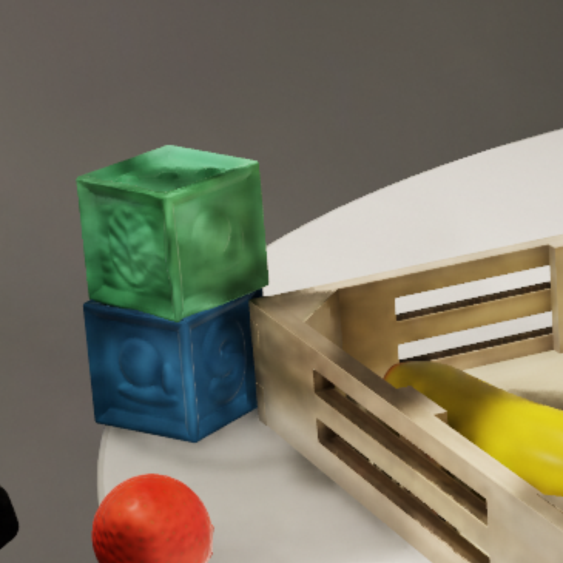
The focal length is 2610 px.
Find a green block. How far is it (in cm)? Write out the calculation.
Pixel: (162, 216)
Edges: (83, 243), (263, 224)
Size in the image = sqrt((263 - 83)^2 + (243 - 224)^2) = 181 px
Physical size: about 7.4 cm
Distance = focal length * physical size / size in the image = 2610 * 7.4 / 181 = 106.7 cm
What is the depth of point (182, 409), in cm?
106.6
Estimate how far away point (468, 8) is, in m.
2.37
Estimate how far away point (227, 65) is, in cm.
228.3
